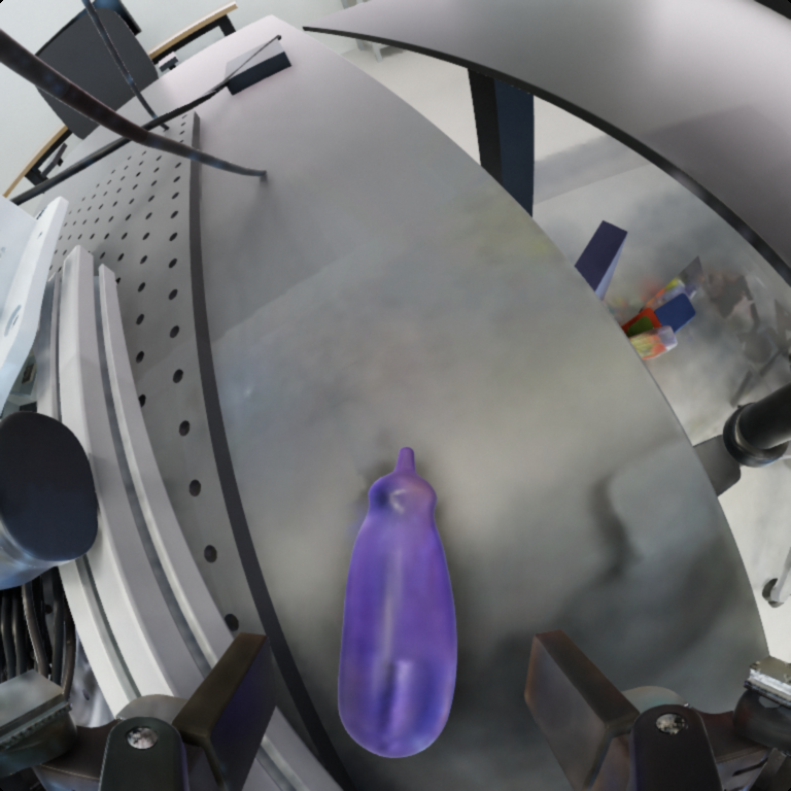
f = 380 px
how much to nudge the hand left or right for the dark cable at (30,620)
Use cm.
My estimate is 15 cm left.
How far off is point (350,376) from the hand's fingertips (cm)?
Roughly 10 cm.
How much more must the gripper move forward for its fingers to be level with point (340,83) (cm)?
Still 13 cm.
How far must I push the gripper forward so the fingertips line up with point (441,156) (cm)?
8 cm or so.
For the fingers to point straight at point (340,83), how much horizontal and vertical travel is needed (cm)?
5 cm left and 33 cm up.
How far is the dark cable at (30,620) from where the picture was taken (cm)?
It's roughly 8 cm from the lens.
